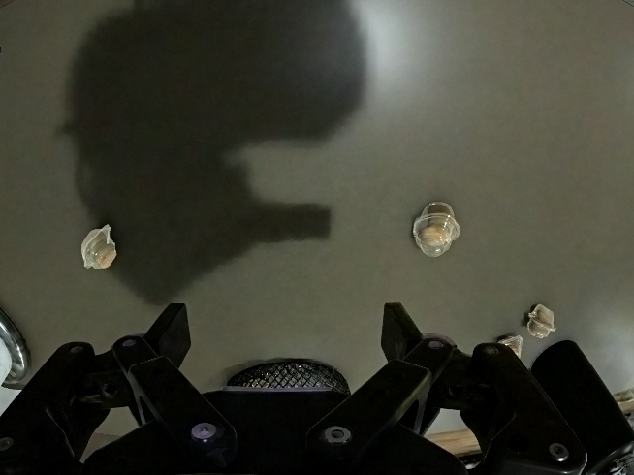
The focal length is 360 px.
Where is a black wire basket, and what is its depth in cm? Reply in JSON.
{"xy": [248, 374], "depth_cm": 43.9}
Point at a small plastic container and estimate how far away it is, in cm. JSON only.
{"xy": [541, 315], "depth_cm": 36.5}
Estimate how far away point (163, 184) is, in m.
0.308
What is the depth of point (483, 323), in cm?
40.1
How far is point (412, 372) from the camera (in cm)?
8.7
